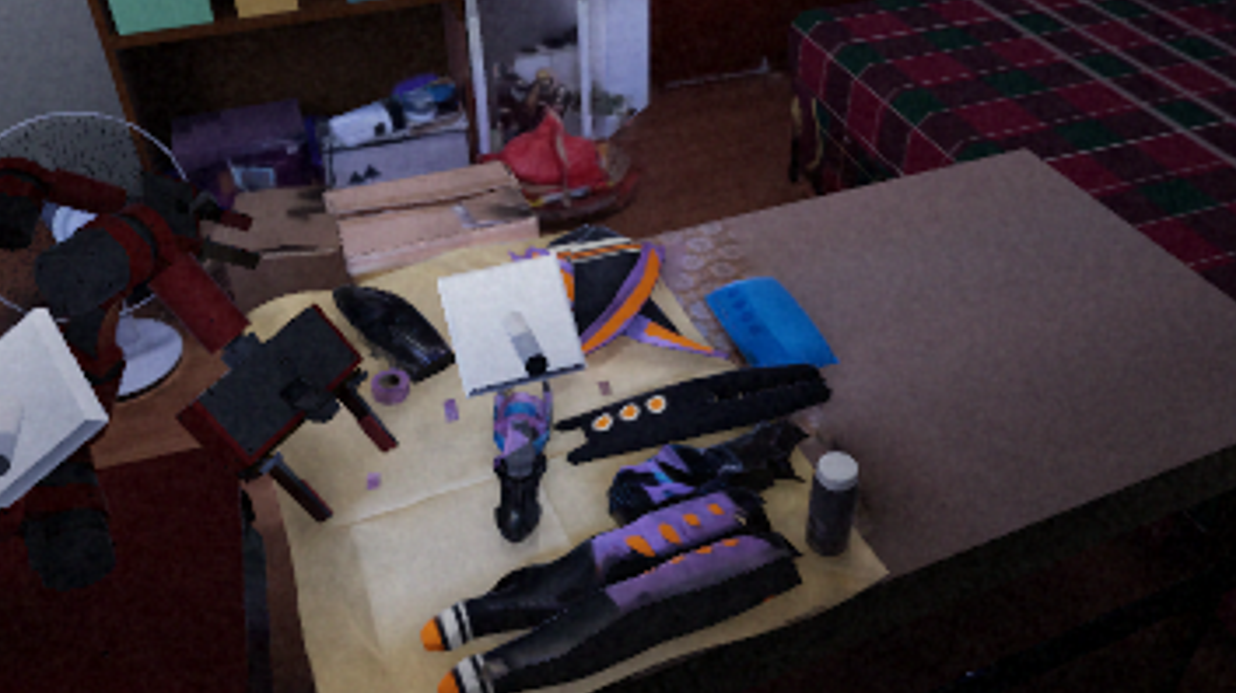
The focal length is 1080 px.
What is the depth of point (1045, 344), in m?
1.361
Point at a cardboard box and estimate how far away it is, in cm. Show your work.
Pixel: (498, 215)
Edges: (340, 238), (521, 192)
Apparent size = sqrt((521 - 340)**2 + (238 - 192)**2) = 187 px
Physical size ~ 26.9 cm
Depth = focal length * physical size / apparent size = 1080 * 26.9 / 187 = 155.4 cm
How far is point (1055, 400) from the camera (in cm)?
127.9
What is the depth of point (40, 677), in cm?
142.4
